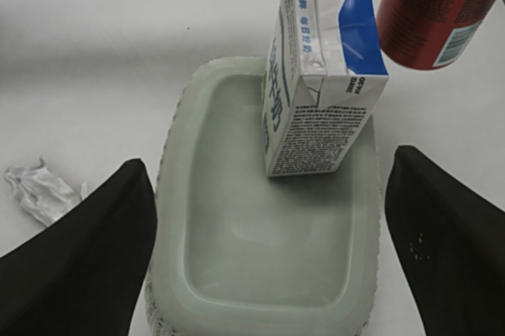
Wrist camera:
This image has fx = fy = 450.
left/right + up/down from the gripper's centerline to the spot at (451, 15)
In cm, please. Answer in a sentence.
Move 9.0 centimeters to the right and 1.2 centimeters up.
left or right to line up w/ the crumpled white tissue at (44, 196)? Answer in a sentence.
I'm going with left.
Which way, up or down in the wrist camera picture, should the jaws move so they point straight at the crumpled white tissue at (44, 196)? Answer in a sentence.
Shift down, then it points at the crumpled white tissue at (44, 196).
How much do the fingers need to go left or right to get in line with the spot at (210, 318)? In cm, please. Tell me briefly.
Maybe 3.2 centimeters to the left.
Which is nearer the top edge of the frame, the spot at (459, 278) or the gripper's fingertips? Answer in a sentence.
The gripper's fingertips are closer to the top edge than the spot at (459, 278).
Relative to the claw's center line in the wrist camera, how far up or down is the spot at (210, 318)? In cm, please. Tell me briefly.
Estimate: 12.5 centimeters down.
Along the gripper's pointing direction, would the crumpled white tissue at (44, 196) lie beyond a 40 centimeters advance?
No
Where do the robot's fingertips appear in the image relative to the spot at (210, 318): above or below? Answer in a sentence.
In the image, the robot's fingertips are above the spot at (210, 318).
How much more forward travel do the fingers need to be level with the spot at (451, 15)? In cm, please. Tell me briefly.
About 12.0 centimeters, forward only.
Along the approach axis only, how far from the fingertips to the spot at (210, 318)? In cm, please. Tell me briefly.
Around 5.7 centimeters forward.
